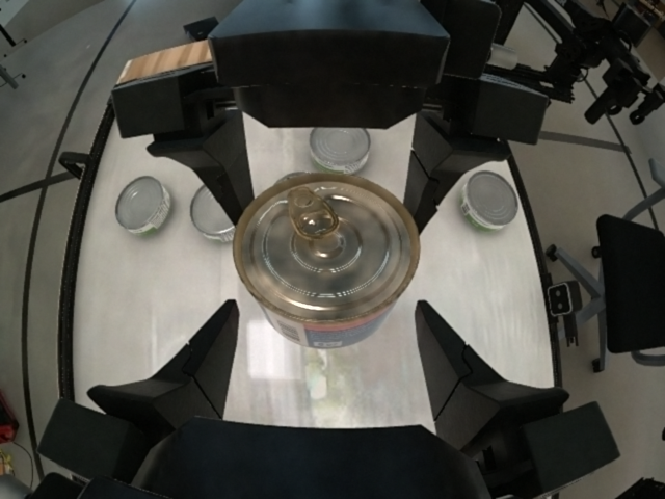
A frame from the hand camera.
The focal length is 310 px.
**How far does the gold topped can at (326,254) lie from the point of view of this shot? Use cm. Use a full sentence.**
In this image, the depth of the gold topped can at (326,254) is roughly 13.9 cm.

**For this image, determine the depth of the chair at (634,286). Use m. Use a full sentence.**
From the viewpoint of this photo, the chair at (634,286) is 0.704 m away.

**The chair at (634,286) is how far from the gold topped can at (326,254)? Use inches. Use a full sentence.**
The vector from the gold topped can at (326,254) to the chair at (634,286) has a length of 47.4 in.

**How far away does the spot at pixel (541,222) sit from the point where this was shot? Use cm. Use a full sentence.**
In camera coordinates, the spot at pixel (541,222) has a depth of 128.8 cm.

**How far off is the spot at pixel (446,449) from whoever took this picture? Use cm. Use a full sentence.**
The range from the camera to the spot at pixel (446,449) is 2.6 cm.

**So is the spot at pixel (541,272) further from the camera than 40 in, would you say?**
nope

